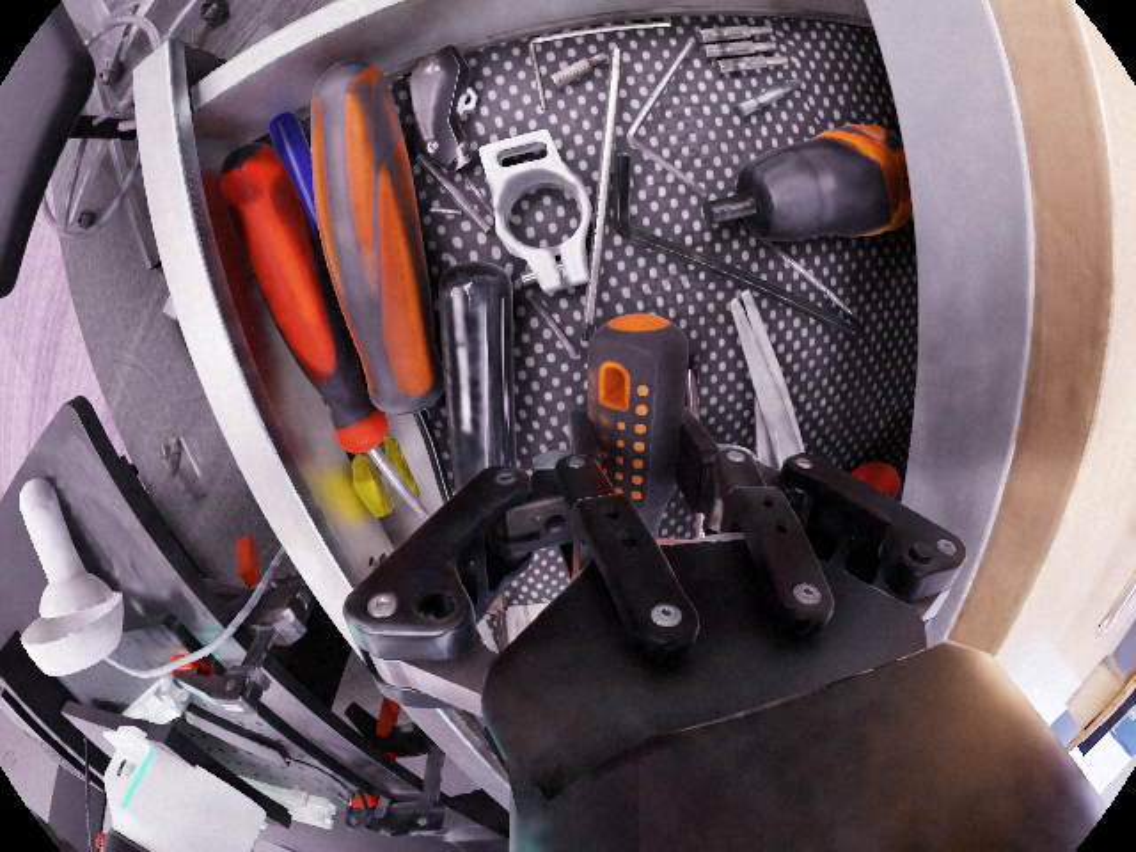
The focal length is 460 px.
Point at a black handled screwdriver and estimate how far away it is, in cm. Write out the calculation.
Pixel: (489, 364)
Opposite edges: (443, 375), (512, 374)
Apparent size = √((512 − 443)² + (375 − 374)²) = 69 px
Physical size ≈ 2.2 cm
Depth = focal length × physical size / apparent size = 460 × 2.2 / 69 = 14.7 cm
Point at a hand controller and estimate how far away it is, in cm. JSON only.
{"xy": [87, 616], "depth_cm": 18.8}
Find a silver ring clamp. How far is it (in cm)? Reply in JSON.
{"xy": [520, 176], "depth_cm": 12.5}
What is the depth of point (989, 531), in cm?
8.1
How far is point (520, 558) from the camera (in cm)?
11.7
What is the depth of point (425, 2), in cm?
8.0
